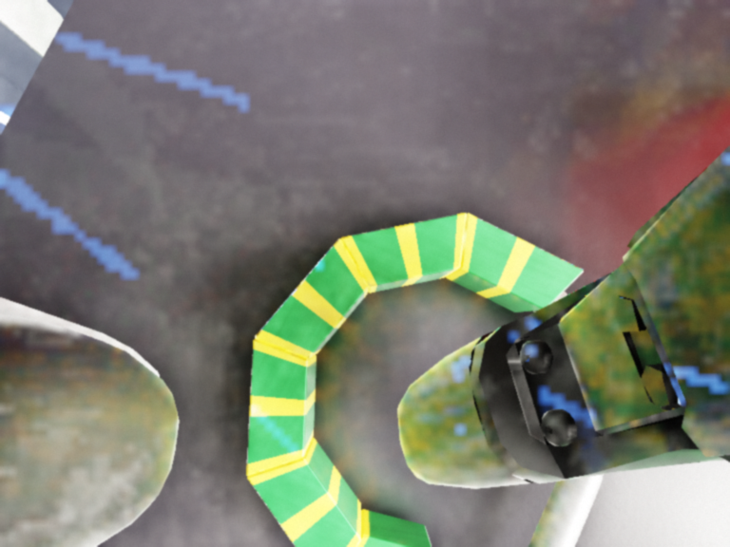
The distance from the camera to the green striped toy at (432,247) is 7.9 centimetres.
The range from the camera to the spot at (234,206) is 9.5 centimetres.
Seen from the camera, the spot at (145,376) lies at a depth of 6.7 centimetres.
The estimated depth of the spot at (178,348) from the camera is 9.2 centimetres.
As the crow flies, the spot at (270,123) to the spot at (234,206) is 1.7 centimetres.
